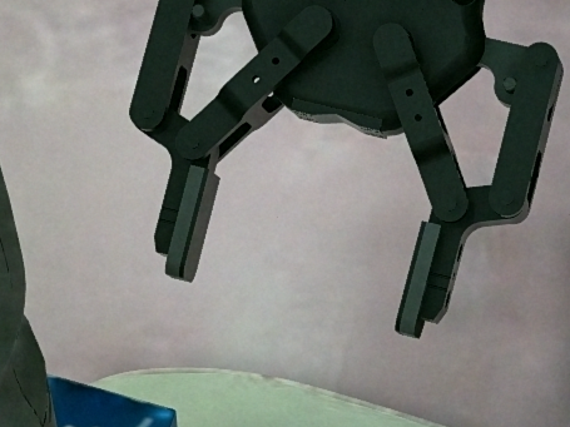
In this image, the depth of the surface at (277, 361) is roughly 1.33 meters.
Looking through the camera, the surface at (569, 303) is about 1.35 meters away.
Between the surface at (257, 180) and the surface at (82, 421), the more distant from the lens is the surface at (257, 180).
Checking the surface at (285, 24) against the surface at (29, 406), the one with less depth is the surface at (29, 406).
